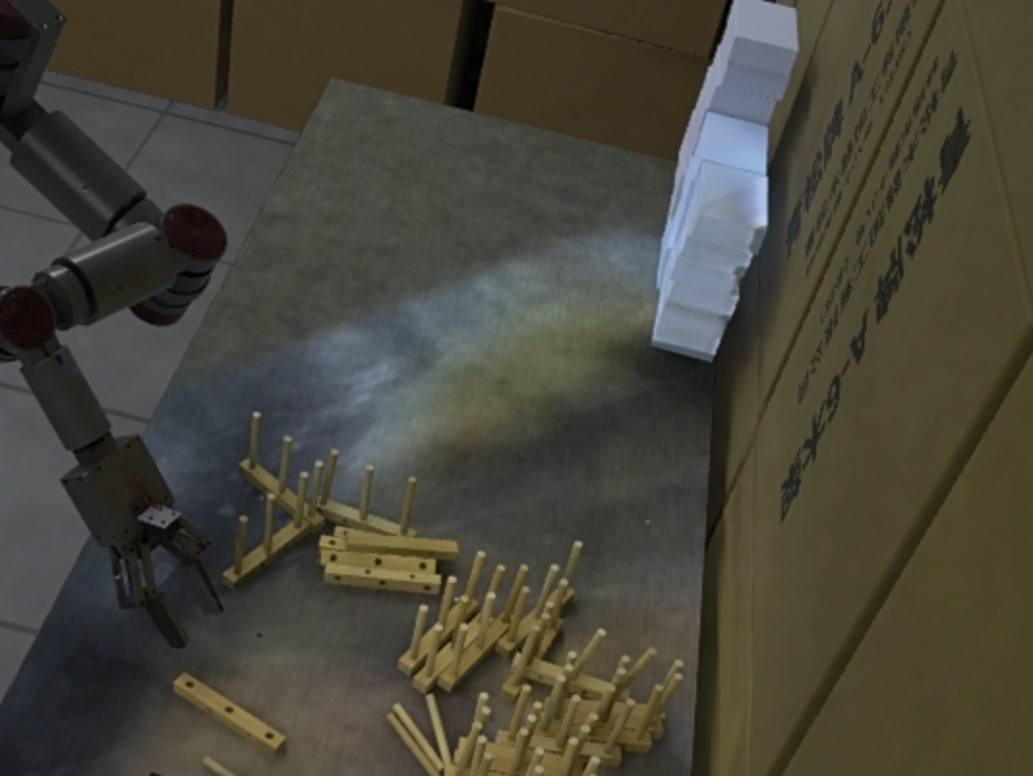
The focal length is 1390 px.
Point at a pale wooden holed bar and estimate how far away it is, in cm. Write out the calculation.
Position in the image: (194, 691)
Edge pixels: (176, 679), (282, 748)
Span in the image = √((282 - 176)² + (748 - 679)²) = 126 px
Real span ≈ 13.8 cm
Depth = focal length × real span / span in the image = 1390 × 13.8 / 126 = 152.2 cm
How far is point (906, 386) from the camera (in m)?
1.227
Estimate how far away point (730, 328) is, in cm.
226.8
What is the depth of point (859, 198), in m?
1.583
